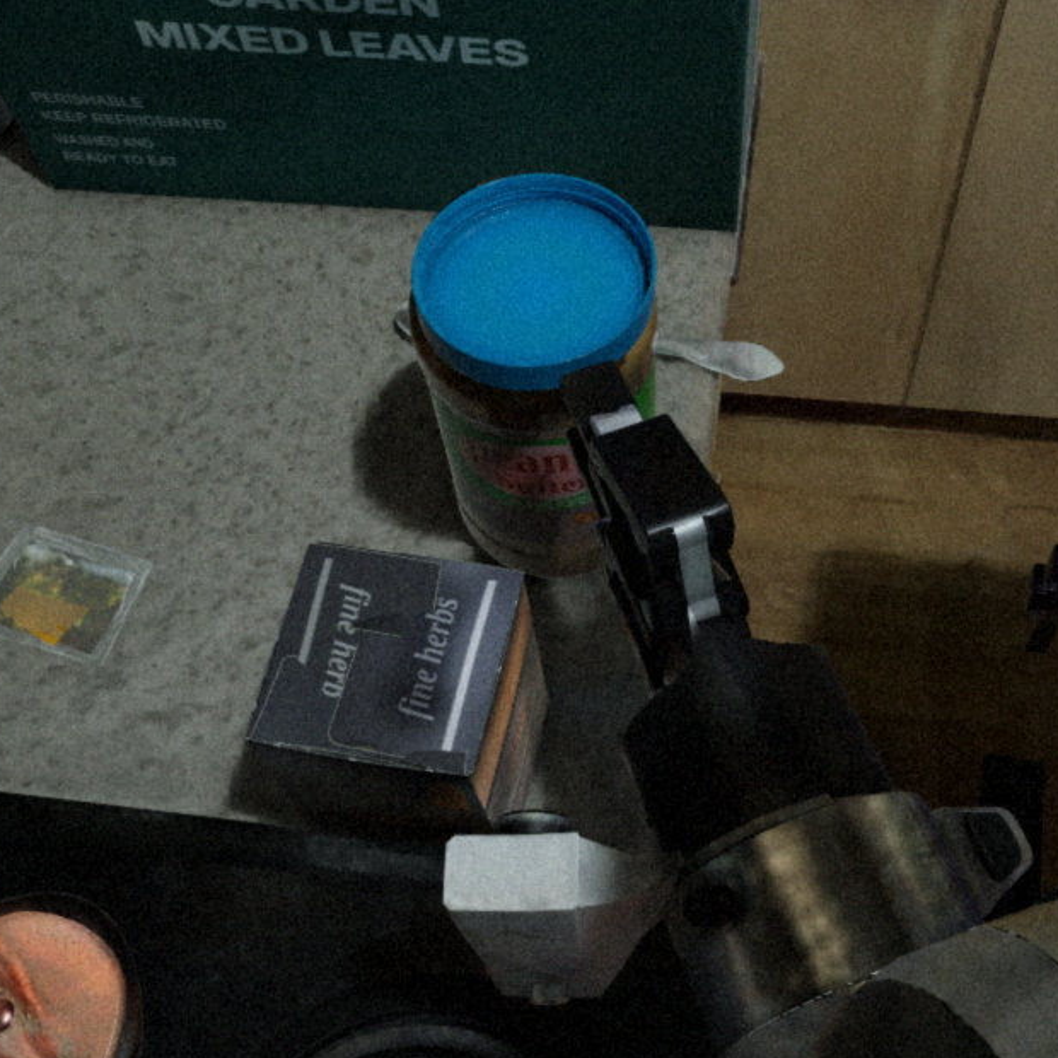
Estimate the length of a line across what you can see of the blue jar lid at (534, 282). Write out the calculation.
Actual size ≈ 9.4 cm
Edges: (411, 282), (655, 282)
Apparent size = 655 − 411 = 244 px
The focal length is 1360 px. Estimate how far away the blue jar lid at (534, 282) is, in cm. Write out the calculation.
Depth = focal length × actual size / apparent size = 1360 × 9.4 / 244 = 52.4 cm
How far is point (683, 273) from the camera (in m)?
0.76
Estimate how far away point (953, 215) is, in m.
1.32
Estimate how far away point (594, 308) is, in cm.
52.3
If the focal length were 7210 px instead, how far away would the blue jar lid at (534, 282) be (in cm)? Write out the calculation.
Depth = focal length × actual size / apparent size = 7210 × 9.4 / 244 = 277.8 cm
